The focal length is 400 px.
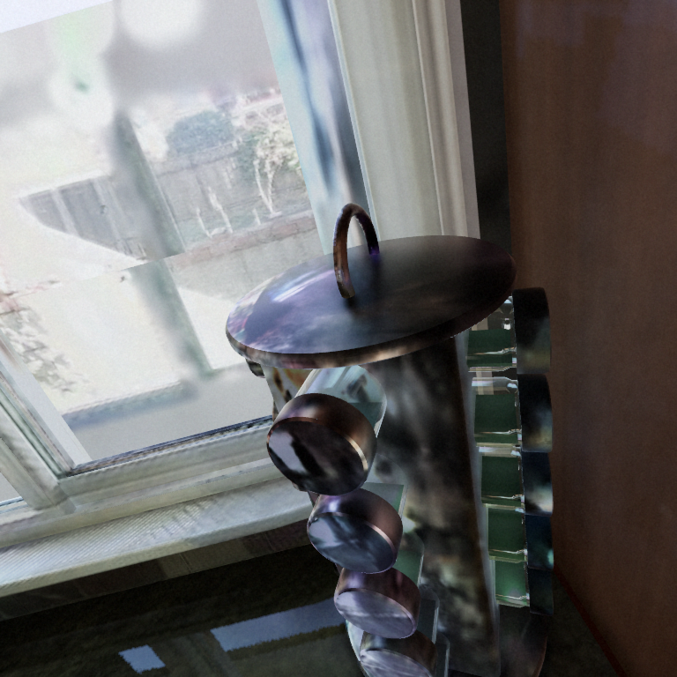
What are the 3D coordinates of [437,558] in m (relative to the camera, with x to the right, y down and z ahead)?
(0.061, 0.135, 0.246)

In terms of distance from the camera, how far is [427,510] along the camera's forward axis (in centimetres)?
22.7

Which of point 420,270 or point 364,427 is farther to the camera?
point 420,270

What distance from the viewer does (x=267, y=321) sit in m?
0.206

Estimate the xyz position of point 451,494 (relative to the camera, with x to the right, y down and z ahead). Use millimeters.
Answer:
(61, 84, 215)

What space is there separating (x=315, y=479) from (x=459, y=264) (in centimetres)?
13.0

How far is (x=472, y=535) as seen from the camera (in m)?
0.228

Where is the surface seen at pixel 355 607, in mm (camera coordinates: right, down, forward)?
(9, 146, 218)

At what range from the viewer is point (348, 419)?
161 millimetres

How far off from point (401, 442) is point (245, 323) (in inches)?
4.06

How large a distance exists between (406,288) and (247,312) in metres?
0.091

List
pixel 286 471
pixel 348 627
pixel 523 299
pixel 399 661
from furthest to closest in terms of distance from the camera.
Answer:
pixel 348 627, pixel 399 661, pixel 523 299, pixel 286 471

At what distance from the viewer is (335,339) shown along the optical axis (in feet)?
0.563

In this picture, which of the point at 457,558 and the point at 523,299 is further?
the point at 457,558

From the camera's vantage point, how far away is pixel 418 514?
0.231 metres

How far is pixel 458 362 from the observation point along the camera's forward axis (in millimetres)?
183

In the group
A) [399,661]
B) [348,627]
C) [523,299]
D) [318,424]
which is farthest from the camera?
[348,627]

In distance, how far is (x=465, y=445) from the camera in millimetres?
200

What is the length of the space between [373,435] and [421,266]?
0.097 metres

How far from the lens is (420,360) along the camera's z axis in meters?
0.180

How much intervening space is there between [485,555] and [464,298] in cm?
18.8

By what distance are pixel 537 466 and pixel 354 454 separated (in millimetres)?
151

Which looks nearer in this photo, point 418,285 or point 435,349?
point 435,349
